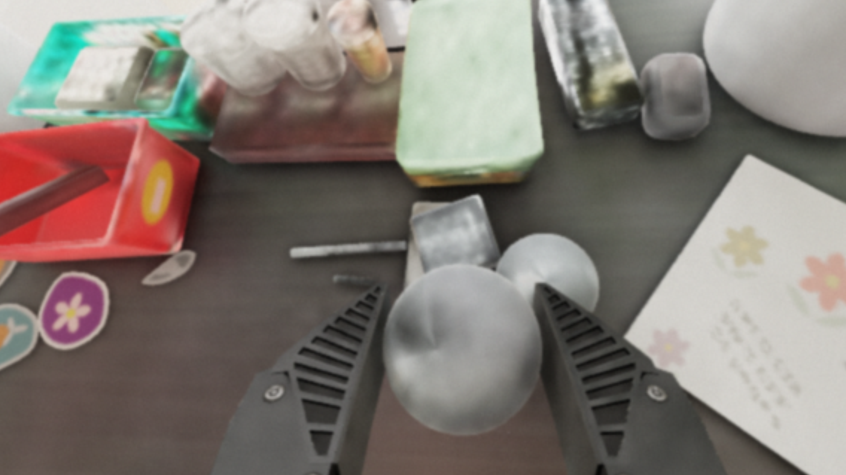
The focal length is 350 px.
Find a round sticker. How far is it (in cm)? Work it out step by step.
Location: (17, 331)
Edges: (8, 304), (8, 366)
Size in pixels = 366 − 304 = 62 px
Physical size ≈ 4.9 cm
Depth = focal length × physical size / size in pixels = 350 × 4.9 / 62 = 27.7 cm
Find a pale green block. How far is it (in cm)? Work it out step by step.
Location: (477, 101)
Edges: (400, 93), (535, 81)
Size in pixels = √((535 − 400)² + (93 − 81)²) = 136 px
Physical size ≈ 9.0 cm
Depth = focal length × physical size / size in pixels = 350 × 9.0 / 136 = 23.2 cm
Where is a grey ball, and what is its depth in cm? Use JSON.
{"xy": [455, 380], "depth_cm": 10.0}
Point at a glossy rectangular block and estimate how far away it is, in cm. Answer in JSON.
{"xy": [596, 81], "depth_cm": 24.2}
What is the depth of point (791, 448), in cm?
18.0
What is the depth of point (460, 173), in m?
0.23
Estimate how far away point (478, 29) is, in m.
0.25
